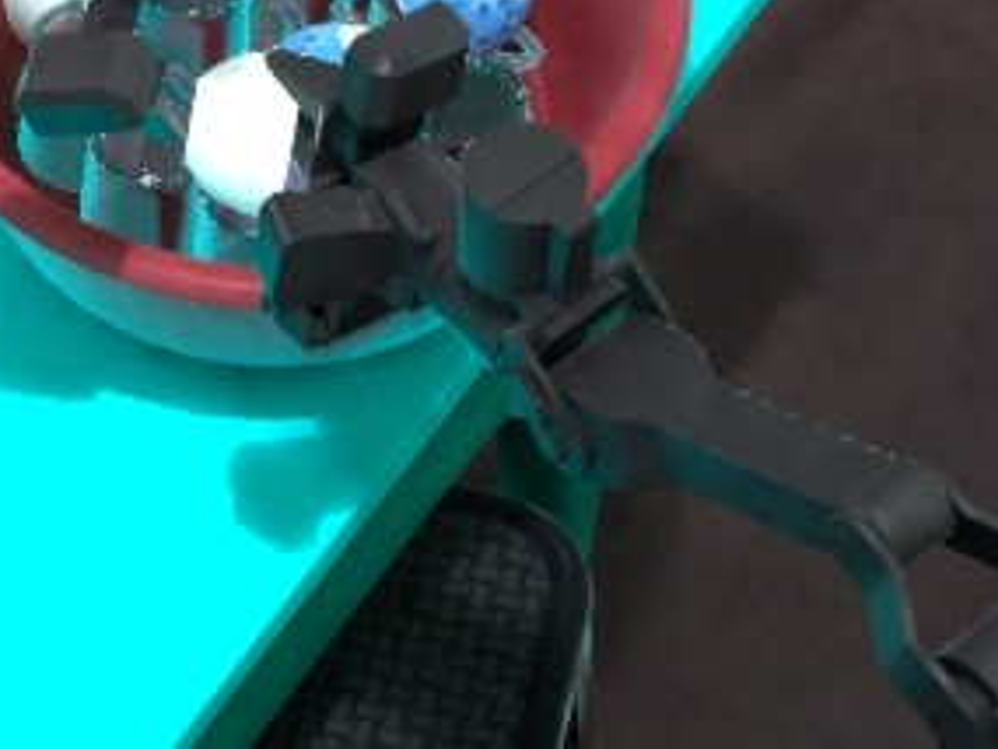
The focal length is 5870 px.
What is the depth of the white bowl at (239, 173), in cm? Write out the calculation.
True size ≈ 7.4 cm
Edge pixels: (228, 206), (255, 52)
Apparent size = √((255 - 228)² + (206 - 52)²) = 156 px
Depth = focal length × true size / apparent size = 5870 × 7.4 / 156 = 278.4 cm
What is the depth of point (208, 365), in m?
3.022
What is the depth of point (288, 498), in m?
2.972
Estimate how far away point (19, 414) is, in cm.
300.3
